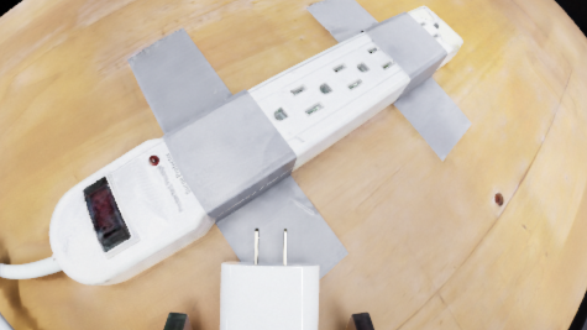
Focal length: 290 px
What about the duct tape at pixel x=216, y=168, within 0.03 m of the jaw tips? No.
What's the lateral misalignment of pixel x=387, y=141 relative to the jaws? Best guess: 0.072 m to the right.
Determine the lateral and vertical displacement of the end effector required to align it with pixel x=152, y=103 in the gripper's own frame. The gripper should go 0.072 m to the left and 0.069 m up.
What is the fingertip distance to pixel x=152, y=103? Around 0.137 m, I'd say.
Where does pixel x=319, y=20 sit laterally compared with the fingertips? Should be 0.040 m to the right.
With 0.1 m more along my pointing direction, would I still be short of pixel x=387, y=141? No.
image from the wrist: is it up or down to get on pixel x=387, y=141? Up, in its own frame.
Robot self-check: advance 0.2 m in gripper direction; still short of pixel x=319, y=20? No.
